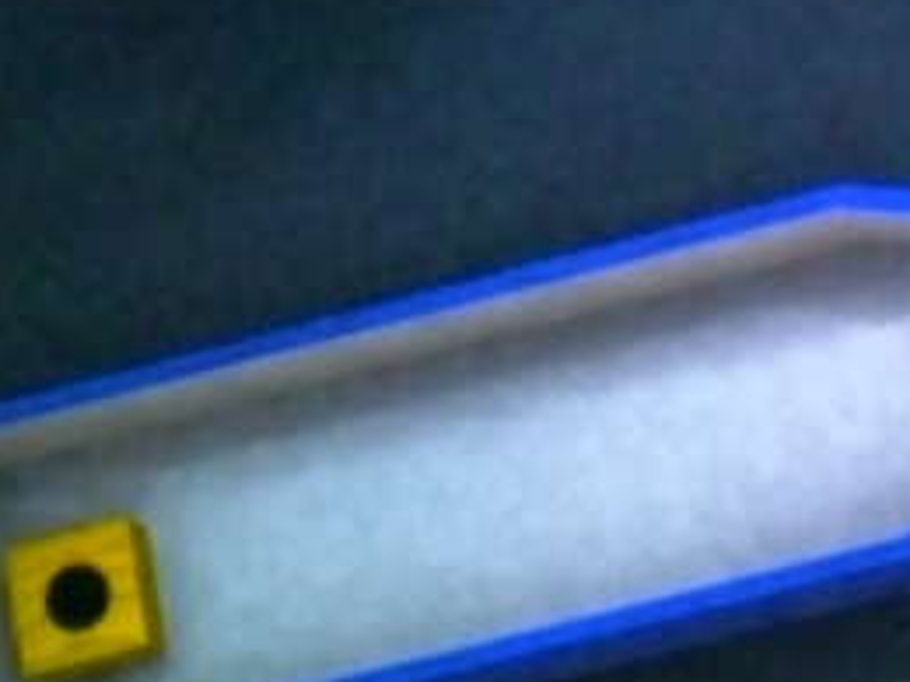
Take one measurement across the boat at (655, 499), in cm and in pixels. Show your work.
Real size ≈ 6.7 cm
Endpoints: (593, 248), (692, 646)
Size in pixels = √((692 - 593)² + (646 - 248)²) = 410 px
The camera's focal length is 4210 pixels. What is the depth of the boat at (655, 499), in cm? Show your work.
Distance from the camera = focal length × real size / size in pixels = 4210 × 6.7 / 410 = 68.8 cm
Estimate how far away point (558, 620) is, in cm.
69.6
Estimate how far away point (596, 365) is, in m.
0.707
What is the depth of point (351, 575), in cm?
70.5
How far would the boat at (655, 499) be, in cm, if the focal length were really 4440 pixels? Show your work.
Distance from the camera = focal length × real size / size in pixels = 4440 × 6.7 / 410 = 72.6 cm
